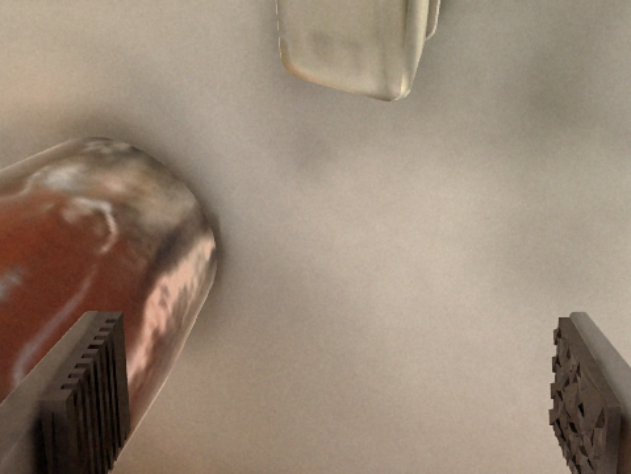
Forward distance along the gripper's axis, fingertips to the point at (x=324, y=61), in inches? 1.8
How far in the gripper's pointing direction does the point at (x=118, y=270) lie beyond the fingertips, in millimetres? 69
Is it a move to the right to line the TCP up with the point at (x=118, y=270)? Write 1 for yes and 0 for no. 0
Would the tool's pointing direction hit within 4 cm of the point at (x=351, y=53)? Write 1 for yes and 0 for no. 0
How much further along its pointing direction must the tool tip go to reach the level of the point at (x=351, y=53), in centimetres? 4.2
